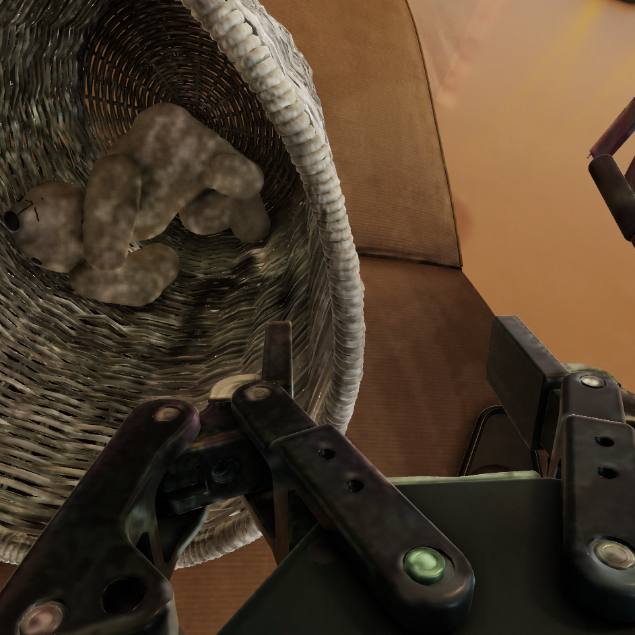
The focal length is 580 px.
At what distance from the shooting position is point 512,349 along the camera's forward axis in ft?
0.499

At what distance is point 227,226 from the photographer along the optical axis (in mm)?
426

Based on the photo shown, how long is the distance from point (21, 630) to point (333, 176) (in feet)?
0.401

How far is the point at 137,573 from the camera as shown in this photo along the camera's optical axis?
7.9 centimetres

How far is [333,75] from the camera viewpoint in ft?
1.904

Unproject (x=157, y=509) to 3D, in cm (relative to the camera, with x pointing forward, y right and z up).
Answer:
(11.9, -3.3, -4.0)

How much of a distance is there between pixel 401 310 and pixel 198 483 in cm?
35.0

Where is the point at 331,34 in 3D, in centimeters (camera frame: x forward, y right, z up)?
(61.4, 1.5, 29.9)

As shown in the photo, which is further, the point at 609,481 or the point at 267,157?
the point at 267,157

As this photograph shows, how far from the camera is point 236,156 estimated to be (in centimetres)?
38.1

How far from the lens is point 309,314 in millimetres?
296

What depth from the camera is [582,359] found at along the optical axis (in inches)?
45.01

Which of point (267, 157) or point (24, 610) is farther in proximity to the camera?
point (267, 157)

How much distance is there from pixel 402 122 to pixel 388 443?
1.128ft

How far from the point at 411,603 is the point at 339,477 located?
0.080 feet

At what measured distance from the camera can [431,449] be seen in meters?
0.386

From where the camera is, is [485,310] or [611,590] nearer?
[611,590]

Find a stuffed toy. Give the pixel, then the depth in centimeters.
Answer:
[131, 203], 34.2 centimeters
